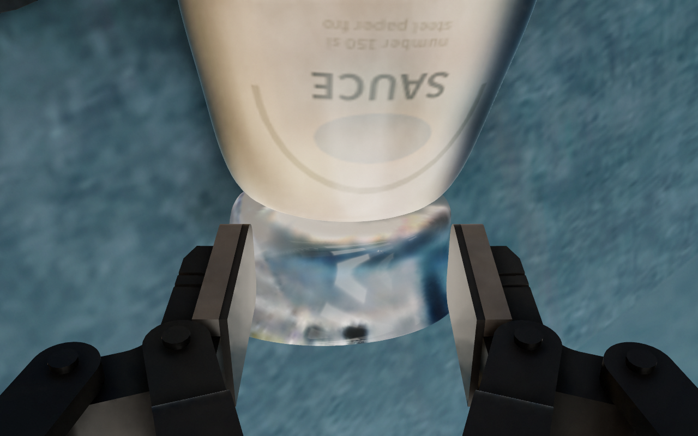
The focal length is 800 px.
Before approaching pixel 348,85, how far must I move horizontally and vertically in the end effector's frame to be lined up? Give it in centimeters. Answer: Left: 0.1 cm, up: 3.4 cm
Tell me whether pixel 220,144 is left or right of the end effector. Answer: Left
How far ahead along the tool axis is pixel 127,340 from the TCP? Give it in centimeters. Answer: 5.9 cm
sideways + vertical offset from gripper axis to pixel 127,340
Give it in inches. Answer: Left: 3.0 in, down: 2.8 in
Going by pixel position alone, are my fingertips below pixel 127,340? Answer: No
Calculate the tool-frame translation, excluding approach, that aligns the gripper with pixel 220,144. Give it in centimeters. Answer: Left: 3.4 cm, up: 1.3 cm
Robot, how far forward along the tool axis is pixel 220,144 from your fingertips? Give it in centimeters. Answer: 3.6 cm
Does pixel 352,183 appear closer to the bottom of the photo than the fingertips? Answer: No
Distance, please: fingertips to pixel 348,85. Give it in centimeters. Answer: 4.3 cm
